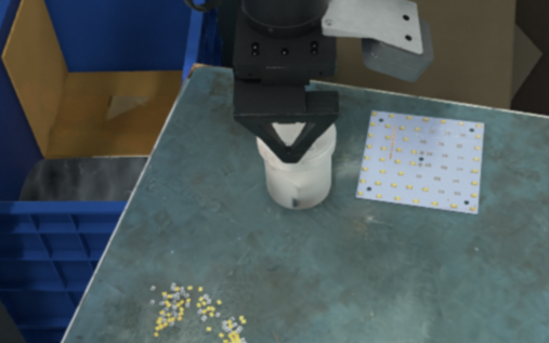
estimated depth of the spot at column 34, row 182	118 centimetres
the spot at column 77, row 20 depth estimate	132 centimetres
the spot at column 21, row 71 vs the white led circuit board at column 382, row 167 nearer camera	The white led circuit board at column 382, row 167
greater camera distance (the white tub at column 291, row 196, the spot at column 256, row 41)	The white tub at column 291, row 196
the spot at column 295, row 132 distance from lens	64 centimetres
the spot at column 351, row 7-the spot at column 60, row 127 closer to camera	The spot at column 351, row 7
